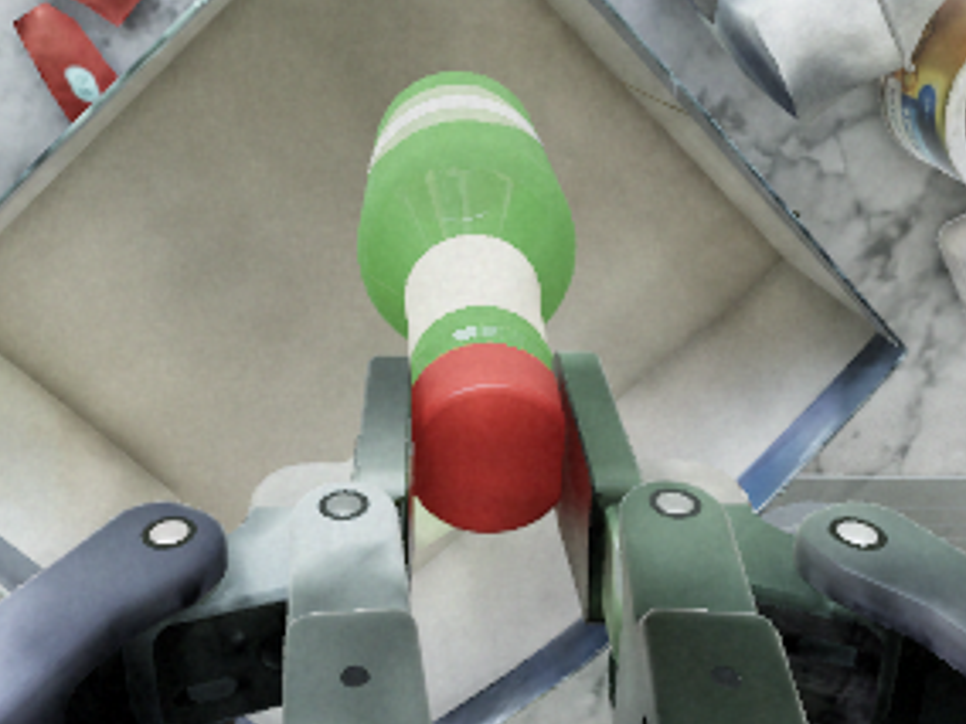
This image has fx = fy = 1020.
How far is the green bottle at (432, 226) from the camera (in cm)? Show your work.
Physical span ≈ 4.6 cm
Endpoints: (357, 234), (570, 213)
Apparent span = √((570 − 357)² + (234 − 213)²) = 214 px
Distance from the camera = focal length × physical span ÷ apparent span = 1020 × 4.6 ÷ 214 = 21.9 cm
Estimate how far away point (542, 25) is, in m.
0.451
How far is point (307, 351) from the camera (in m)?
0.488
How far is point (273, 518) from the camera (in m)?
0.120
